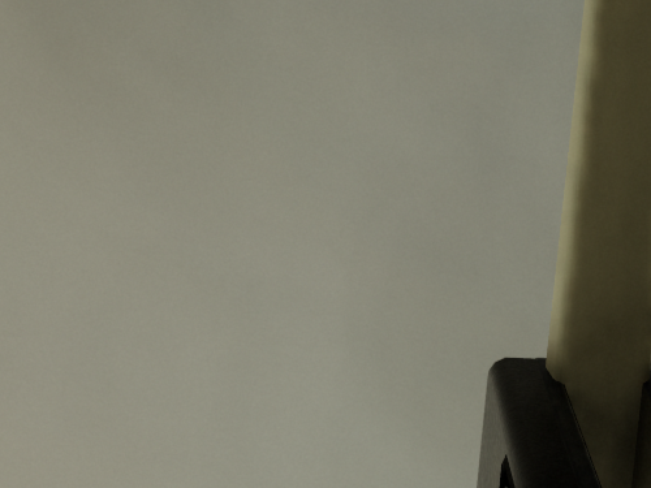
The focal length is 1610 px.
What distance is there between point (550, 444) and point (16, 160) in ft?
0.410

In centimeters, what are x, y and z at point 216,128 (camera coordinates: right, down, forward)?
(-1.7, -1.8, 24.4)

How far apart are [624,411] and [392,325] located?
0.322 ft

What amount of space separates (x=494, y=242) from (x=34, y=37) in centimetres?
7.7

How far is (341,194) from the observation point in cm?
24.8

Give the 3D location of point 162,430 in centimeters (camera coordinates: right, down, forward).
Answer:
(-2.6, 3.0, 26.0)

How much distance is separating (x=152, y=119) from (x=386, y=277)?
0.044m

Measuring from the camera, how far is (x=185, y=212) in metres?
0.248

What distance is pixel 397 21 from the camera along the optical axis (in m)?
0.239

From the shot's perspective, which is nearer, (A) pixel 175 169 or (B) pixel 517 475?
(B) pixel 517 475

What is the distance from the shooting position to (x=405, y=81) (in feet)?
0.795

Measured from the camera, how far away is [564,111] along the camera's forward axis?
24.4 cm

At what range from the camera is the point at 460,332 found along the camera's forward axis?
0.838 feet

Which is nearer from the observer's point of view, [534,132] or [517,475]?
[517,475]

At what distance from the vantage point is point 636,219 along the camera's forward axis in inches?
6.09

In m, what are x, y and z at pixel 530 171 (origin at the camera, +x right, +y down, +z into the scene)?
(0.031, -0.011, 0.247)

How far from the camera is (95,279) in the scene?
9.90 inches

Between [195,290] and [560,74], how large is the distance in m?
0.065

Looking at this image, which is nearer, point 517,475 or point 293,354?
point 517,475

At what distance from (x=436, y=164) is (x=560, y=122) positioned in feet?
0.065

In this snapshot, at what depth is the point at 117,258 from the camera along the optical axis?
0.822ft
